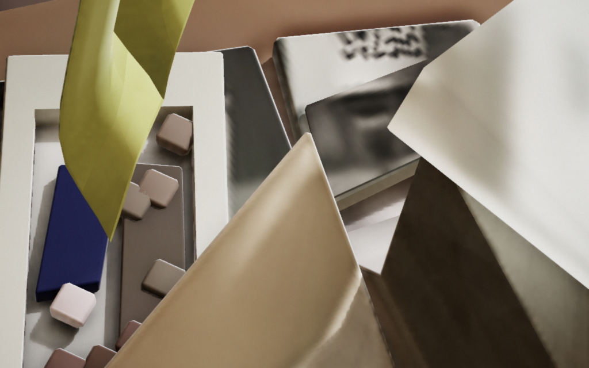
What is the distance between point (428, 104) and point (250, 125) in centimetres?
19.0

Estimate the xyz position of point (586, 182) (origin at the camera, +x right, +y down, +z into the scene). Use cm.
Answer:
(7.7, 0.0, 61.6)

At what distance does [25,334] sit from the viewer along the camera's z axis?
2.482 feet

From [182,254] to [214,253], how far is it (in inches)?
1.48

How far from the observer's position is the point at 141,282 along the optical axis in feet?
2.497

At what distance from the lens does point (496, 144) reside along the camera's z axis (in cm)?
62.3

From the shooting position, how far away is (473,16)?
0.866 m

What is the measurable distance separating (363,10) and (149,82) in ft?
0.843

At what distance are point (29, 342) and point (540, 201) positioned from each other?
214 millimetres

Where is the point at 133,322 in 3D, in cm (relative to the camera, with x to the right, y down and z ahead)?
(-5.1, 4.4, 75.2)

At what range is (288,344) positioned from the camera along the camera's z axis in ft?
2.358

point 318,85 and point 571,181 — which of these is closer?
point 571,181

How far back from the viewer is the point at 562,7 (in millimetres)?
652

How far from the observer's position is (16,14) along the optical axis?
0.851 meters

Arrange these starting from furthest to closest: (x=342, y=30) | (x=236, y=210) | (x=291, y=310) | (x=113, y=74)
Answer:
(x=342, y=30) → (x=236, y=210) → (x=291, y=310) → (x=113, y=74)

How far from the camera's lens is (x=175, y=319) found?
2.362 feet

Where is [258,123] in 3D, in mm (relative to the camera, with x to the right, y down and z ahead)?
(-12, -21, 807)

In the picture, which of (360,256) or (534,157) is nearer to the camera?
(534,157)

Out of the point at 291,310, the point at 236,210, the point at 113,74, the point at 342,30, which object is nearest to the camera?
the point at 113,74

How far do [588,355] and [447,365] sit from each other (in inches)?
3.15

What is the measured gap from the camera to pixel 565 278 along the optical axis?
0.626 meters

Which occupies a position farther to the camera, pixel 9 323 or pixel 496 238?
pixel 9 323

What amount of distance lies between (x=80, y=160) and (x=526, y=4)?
133mm
